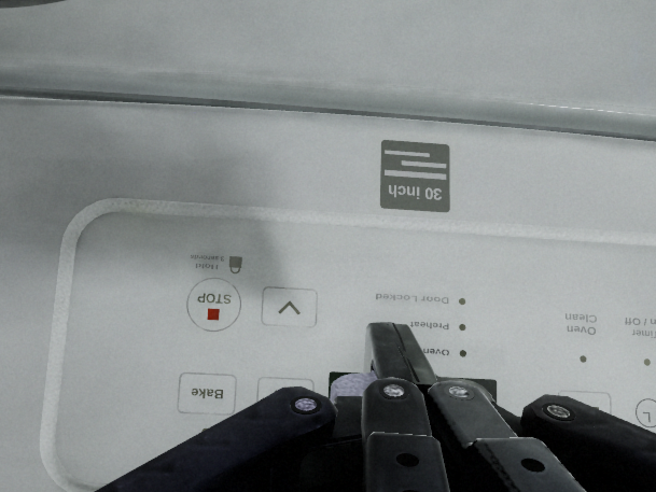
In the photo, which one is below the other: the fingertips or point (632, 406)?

point (632, 406)

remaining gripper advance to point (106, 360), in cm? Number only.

2.9

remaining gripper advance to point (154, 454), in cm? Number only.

1.7

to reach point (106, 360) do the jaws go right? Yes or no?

no

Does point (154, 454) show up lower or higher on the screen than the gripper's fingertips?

lower

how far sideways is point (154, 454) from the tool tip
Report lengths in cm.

left 6.9

